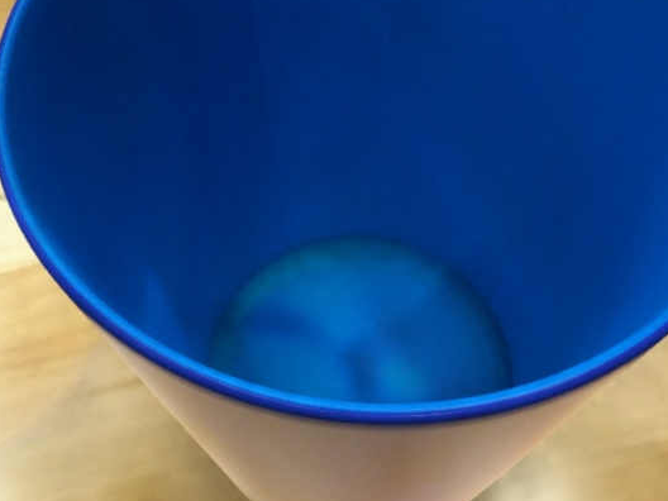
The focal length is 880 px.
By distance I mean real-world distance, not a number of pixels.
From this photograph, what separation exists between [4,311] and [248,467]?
0.314 feet

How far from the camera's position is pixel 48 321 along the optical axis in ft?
0.598

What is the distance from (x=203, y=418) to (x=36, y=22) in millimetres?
48

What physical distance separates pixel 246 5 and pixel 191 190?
0.109ft

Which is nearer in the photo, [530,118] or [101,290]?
[101,290]

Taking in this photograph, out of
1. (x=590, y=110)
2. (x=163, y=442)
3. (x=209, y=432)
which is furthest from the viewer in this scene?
(x=163, y=442)

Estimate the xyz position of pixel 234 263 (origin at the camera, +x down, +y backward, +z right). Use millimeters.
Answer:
(3, -171, -19)

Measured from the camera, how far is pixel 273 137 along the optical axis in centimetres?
15.4

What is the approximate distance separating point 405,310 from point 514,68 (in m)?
0.060

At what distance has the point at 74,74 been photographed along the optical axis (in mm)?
108

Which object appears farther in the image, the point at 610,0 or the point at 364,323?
the point at 364,323

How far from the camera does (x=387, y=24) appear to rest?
0.455 ft

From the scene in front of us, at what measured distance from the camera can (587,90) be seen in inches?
4.93

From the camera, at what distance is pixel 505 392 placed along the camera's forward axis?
74 millimetres

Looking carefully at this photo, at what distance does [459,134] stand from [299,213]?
0.125ft

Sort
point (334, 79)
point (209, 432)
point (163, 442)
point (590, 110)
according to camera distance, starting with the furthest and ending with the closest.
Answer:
point (163, 442), point (334, 79), point (590, 110), point (209, 432)

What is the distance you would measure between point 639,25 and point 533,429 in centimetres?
5.6

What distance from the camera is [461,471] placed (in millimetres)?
99

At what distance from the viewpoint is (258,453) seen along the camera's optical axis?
0.313ft

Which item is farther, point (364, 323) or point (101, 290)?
point (364, 323)

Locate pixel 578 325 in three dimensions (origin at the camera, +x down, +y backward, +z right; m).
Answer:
(0.011, -0.134, 0.037)

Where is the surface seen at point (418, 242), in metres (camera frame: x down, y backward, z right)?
(-0.002, -0.180, 0.017)

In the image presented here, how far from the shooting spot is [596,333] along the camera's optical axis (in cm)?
12.2
